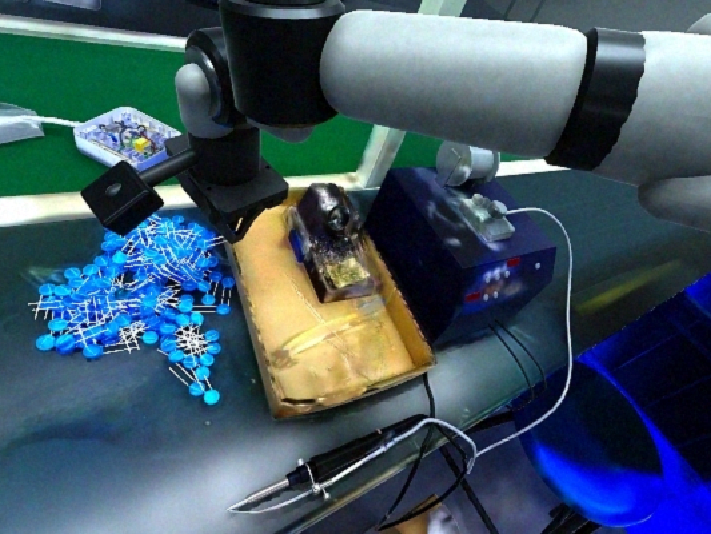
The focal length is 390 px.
Operator: The dark soldering iron stand near (324, 218) and pixel (283, 63): which of them is farther from the lens? Use a full sentence.
Robot: Between the dark soldering iron stand near (324, 218) and pixel (283, 63), the greater distance from the camera belongs to the dark soldering iron stand near (324, 218).
Operator: Is pixel (502, 381) nearer the camera than pixel (606, 92) is? True or false?
Robot: false
Operator: which is deeper pixel (491, 247) or pixel (639, 367)
Use a full sentence.
Robot: Between pixel (491, 247) and pixel (639, 367), the one lying at greater depth is pixel (639, 367).
